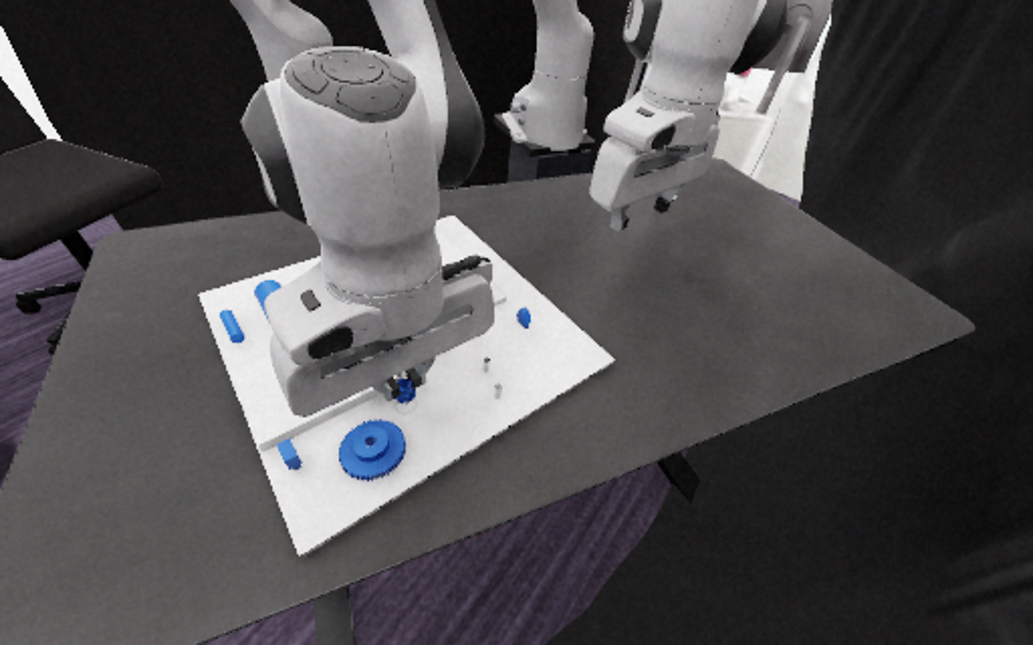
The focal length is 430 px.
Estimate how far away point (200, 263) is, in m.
0.611
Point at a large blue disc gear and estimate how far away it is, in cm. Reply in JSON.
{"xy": [362, 452], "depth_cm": 40.5}
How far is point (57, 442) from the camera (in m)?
0.415
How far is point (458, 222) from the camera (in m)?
0.726
